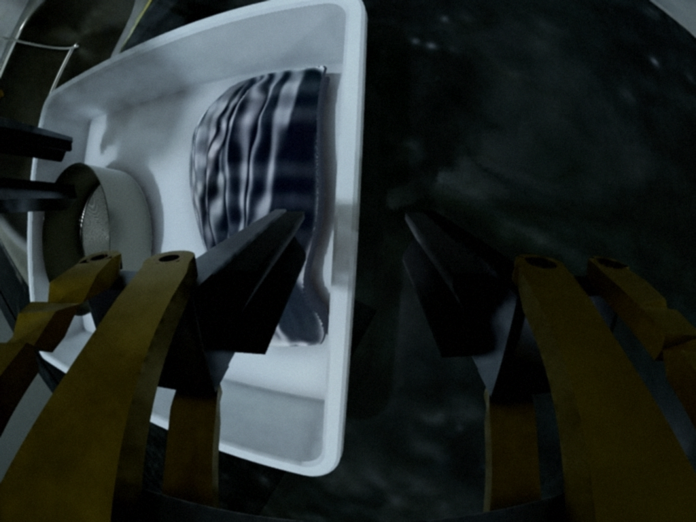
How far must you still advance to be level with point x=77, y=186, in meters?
about 0.089 meters

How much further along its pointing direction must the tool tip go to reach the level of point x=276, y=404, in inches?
about 0.8 inches

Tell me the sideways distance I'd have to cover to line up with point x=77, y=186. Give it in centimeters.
left: 23.8 centimeters

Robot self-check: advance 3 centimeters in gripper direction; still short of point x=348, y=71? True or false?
false

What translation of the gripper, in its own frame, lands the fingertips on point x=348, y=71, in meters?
left: 0.003 meters, then up: 0.068 meters, then forward: 0.015 meters

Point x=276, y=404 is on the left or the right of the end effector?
left

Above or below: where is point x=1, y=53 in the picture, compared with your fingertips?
above

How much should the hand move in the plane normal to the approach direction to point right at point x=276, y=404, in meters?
left: 0.047 meters, then down: 0.111 meters

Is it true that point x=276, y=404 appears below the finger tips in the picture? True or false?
true

